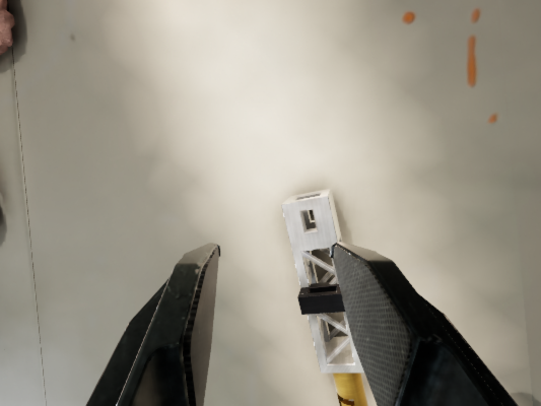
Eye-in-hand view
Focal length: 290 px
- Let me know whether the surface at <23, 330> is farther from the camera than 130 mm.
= Yep.
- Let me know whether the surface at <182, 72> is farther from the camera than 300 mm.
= Nope.
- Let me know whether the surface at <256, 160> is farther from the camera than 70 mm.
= Yep.
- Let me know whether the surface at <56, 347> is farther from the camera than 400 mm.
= Nope.
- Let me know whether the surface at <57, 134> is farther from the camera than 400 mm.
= Nope.
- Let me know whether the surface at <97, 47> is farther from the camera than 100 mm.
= Yep.
